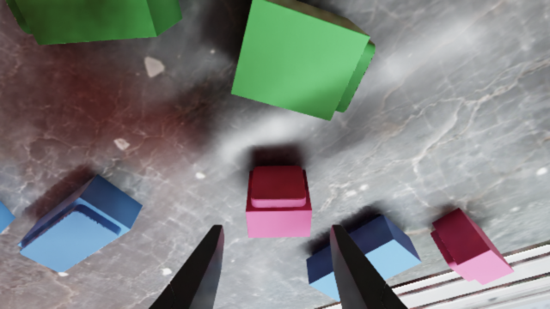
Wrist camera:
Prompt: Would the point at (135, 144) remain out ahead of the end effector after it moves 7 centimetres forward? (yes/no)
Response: no

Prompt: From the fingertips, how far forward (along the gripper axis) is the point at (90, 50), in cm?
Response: 4 centimetres

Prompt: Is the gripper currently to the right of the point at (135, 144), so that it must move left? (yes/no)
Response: yes

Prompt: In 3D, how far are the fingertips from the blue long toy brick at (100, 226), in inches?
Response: 4 inches

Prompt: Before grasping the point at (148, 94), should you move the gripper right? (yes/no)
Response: no

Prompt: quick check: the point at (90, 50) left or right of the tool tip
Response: left

